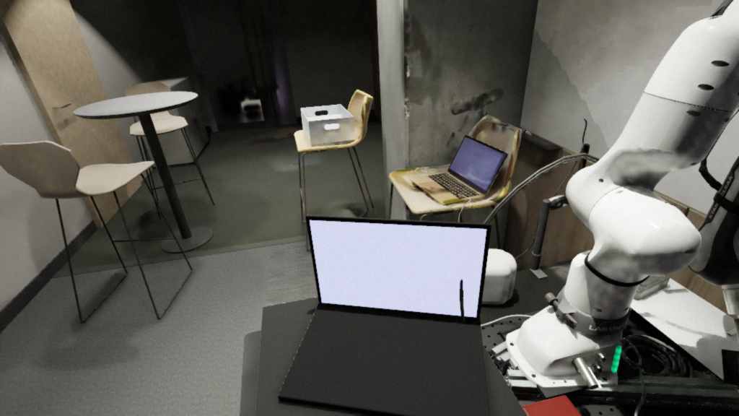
Which of these two is further from the camera: the gold laptop at (479, 173), the grey cable coil at (645, 342)?
Answer: the gold laptop
What's the z-distance of the yellow chair at (361, 133) from the camera? Spell it out.
Answer: two hundred twenty-six centimetres
I'm trying to tell which is farther from the camera, the spot at pixel (509, 170) or the spot at pixel (326, 404).
Answer: the spot at pixel (509, 170)
Estimate the real-world distance between the gold laptop at (479, 173) and the spot at pixel (509, 170). Spell it out.
Answer: fifteen centimetres
